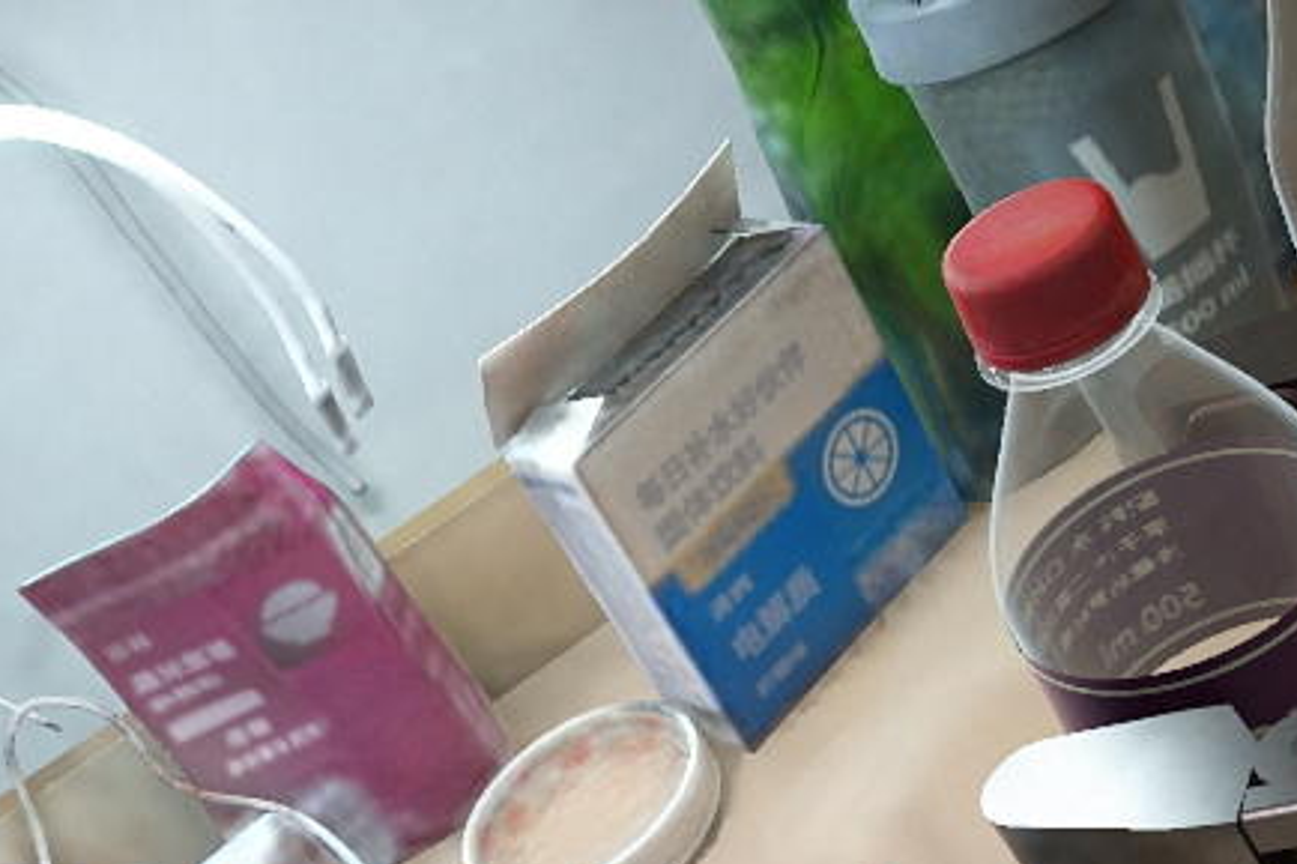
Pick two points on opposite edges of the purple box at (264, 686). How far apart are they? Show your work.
Actual span: about 10.8 cm
Endpoints: (176, 765), (393, 571)
Span in pixels = sqrt((393 - 176)^2 + (765 - 571)^2) = 291 px
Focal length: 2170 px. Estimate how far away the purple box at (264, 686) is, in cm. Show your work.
Depth = focal length * actual span / span in pixels = 2170 * 10.8 / 291 = 80.5 cm
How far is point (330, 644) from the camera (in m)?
0.755
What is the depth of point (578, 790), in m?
0.770
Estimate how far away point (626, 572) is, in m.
0.710
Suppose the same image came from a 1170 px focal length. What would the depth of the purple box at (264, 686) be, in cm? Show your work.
Depth = focal length * actual span / span in pixels = 1170 * 10.8 / 291 = 43.4 cm
